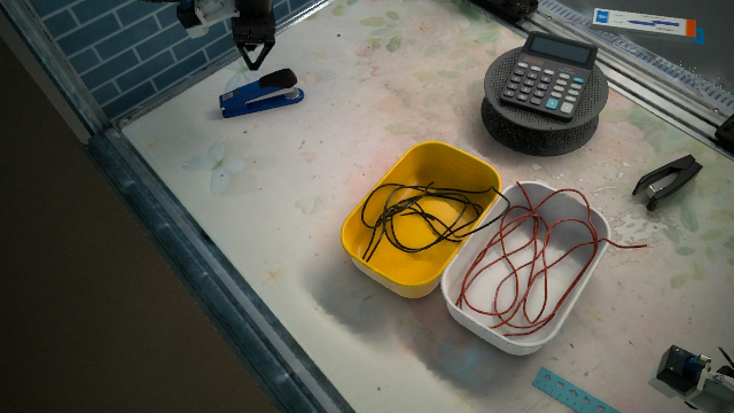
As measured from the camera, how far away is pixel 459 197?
0.909 m

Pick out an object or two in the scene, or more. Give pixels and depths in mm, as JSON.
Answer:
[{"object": "red cable", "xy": [532, 325], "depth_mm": 771}, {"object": "black cable", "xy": [381, 218], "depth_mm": 852}, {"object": "blue stapler", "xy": [263, 98], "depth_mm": 1045}, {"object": "white rectangular box", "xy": [638, 28], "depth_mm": 1077}, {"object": "dark grey spool", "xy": [546, 133], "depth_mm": 968}]

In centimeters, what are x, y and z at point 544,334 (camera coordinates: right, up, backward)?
(23.9, -17.2, -77.1)

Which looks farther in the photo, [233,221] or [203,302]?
[233,221]

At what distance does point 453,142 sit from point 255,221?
359 mm

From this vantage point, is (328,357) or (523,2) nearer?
(328,357)

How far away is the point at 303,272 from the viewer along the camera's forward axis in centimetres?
86.2

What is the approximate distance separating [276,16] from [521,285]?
2.619 ft

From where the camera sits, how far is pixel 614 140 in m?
0.952

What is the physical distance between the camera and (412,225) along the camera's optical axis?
889 mm

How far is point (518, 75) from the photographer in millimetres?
935

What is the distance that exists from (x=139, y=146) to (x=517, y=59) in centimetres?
68.3

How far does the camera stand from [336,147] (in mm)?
994

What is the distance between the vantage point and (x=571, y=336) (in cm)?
77.2

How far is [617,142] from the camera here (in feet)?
3.112

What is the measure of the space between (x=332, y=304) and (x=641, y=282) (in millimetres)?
440

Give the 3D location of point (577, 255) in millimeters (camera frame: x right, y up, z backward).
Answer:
(308, -71, -837)

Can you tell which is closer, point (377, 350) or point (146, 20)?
point (377, 350)
